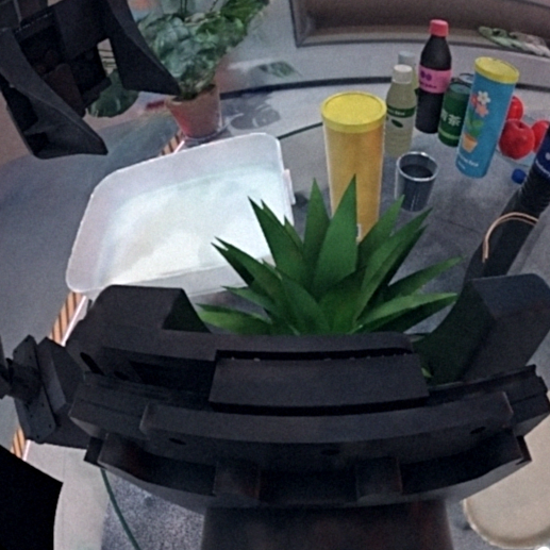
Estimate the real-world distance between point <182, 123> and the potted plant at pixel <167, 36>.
About 61.3 cm.
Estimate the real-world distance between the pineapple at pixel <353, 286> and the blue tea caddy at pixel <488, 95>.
About 42.0 cm.
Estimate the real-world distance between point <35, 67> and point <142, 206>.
About 41.6 cm.
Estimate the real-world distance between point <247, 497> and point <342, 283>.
About 5.8 cm.
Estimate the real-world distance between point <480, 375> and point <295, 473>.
About 4.4 cm.
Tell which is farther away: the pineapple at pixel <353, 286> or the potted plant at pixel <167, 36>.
The potted plant is the farther one.
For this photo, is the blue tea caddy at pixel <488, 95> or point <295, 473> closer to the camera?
That would be point <295, 473>.
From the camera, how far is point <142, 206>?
It's about 55.3 cm away.
